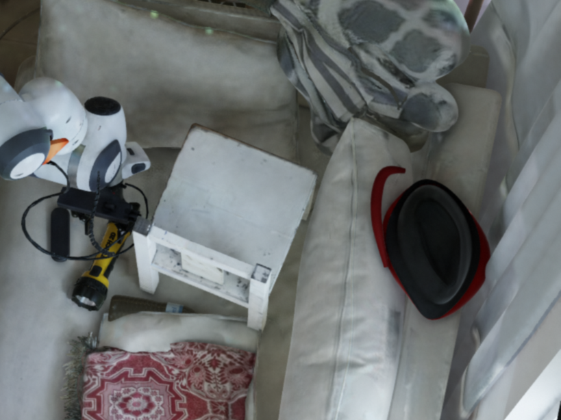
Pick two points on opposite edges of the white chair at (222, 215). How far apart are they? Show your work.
Actual size: about 30.0 cm
Edge pixels: (195, 286), (250, 144)
Size in pixels = sqrt((250 - 195)^2 + (286 - 144)^2) = 152 px
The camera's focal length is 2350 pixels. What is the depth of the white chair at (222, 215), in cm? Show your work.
Distance from the camera = focal length * actual size / size in pixels = 2350 * 30.0 / 152 = 463.8 cm
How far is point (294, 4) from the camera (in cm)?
455.5
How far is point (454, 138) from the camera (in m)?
4.512
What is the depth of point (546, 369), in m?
3.480
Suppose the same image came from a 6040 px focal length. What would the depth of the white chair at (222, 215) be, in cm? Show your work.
Distance from the camera = focal length * actual size / size in pixels = 6040 * 30.0 / 152 = 1192.1 cm
